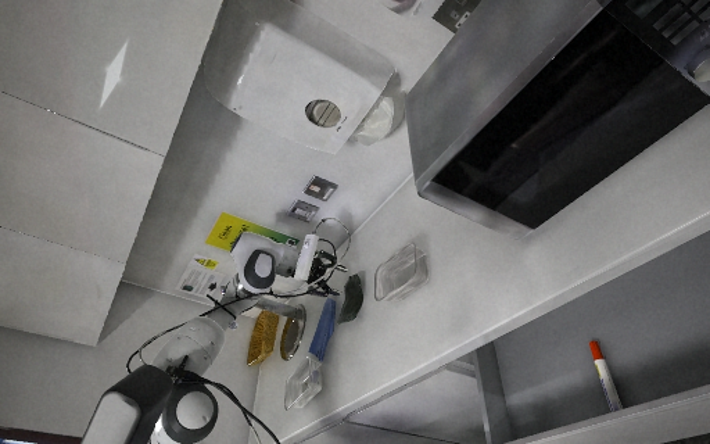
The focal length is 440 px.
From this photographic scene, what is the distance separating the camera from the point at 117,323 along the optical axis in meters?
1.67

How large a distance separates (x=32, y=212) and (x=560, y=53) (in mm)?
1142

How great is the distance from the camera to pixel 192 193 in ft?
4.53

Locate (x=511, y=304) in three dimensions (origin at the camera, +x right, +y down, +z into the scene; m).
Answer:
(0.286, 0.151, 0.798)

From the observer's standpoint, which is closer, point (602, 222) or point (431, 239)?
point (602, 222)

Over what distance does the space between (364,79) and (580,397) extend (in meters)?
0.76

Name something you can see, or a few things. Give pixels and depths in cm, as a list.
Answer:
- blue cloth (326, 319): 141.9 cm
- dark cloth (355, 286): 133.2 cm
- wall cupboard door (57, 294): 131.4 cm
- clear plastic box (408, 274): 112.9 cm

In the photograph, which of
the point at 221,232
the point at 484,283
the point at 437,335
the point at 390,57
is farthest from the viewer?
the point at 221,232

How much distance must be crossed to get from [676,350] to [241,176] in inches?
43.98

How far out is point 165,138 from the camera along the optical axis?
0.85m

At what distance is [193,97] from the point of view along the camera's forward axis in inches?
43.84

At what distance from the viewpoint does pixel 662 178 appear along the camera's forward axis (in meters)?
0.64

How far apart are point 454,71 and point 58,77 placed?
0.69 metres

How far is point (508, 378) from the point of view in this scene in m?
0.98

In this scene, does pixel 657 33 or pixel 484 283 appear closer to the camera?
pixel 657 33

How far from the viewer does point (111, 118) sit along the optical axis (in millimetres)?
820

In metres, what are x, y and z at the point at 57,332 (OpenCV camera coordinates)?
(-1.028, 0.381, 1.505)

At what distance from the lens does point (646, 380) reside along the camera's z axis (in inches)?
28.89
